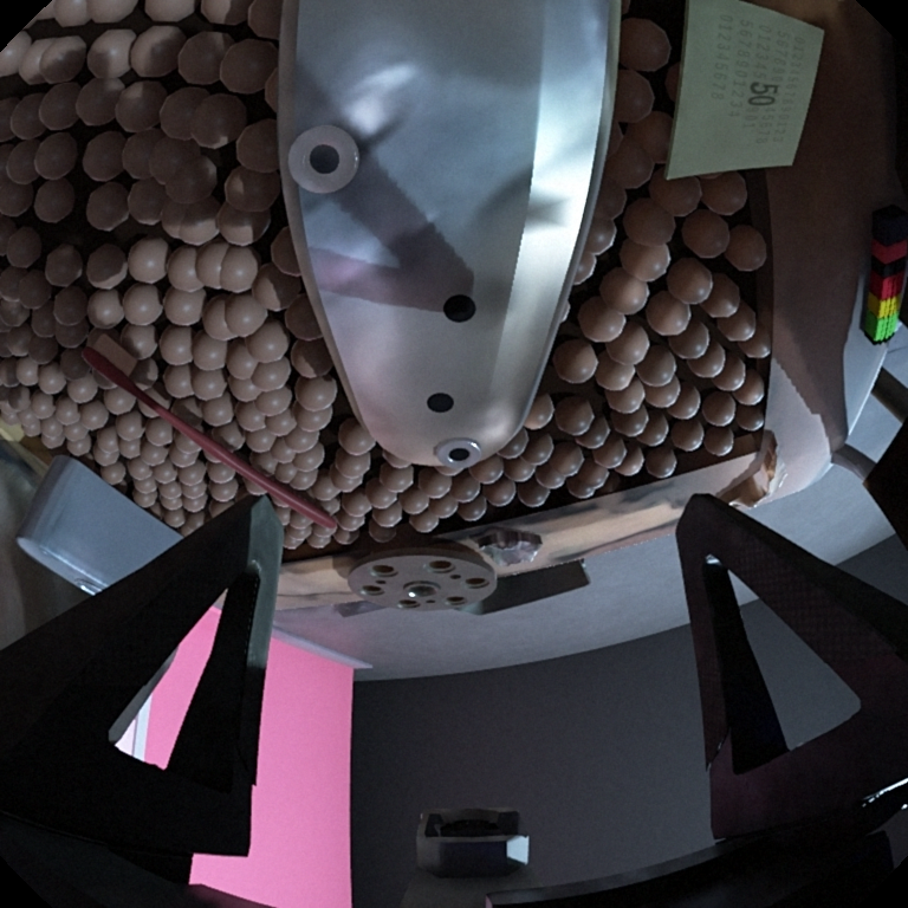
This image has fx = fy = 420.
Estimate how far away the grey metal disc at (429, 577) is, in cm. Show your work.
Real size ~ 11.1 cm
Endpoints: (347, 577), (496, 577)
Apparent size = 496 - 347 = 149 px
Depth = focal length * real size / apparent size = 420 * 11.1 / 149 = 31.3 cm
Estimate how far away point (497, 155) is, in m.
0.078
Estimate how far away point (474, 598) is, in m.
0.335
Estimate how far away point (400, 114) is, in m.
0.069
